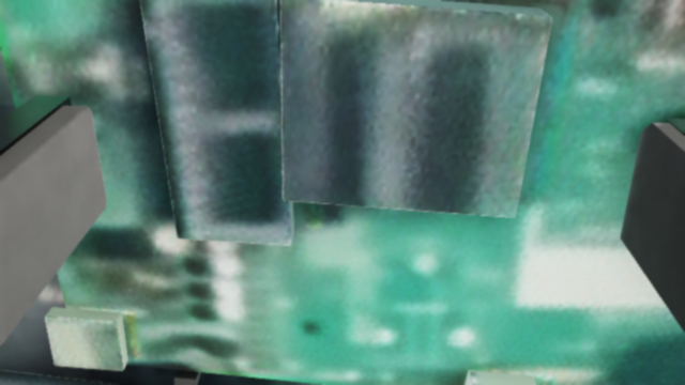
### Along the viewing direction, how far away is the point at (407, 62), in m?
0.080 m.

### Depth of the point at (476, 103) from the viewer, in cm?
8.2 cm.

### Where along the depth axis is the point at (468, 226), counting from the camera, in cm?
9.8 cm.

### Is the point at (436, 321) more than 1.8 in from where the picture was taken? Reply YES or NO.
YES.

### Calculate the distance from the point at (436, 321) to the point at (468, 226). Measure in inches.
0.8 in.

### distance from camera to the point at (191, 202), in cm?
9.2 cm.

